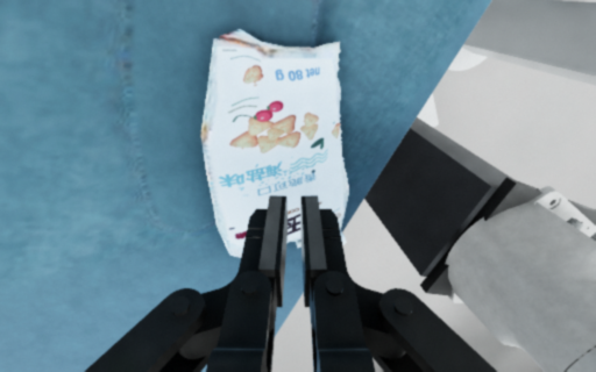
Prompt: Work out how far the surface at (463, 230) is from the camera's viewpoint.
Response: Around 14.6 inches.

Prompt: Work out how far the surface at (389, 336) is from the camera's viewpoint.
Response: Around 3.4 inches.

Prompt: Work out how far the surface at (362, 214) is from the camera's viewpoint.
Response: Around 51.9 inches.

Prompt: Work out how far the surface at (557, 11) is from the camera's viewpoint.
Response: Around 17.1 inches.

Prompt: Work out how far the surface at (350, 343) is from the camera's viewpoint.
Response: Around 3.1 inches.

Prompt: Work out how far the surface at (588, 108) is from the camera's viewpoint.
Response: Around 51.3 inches.

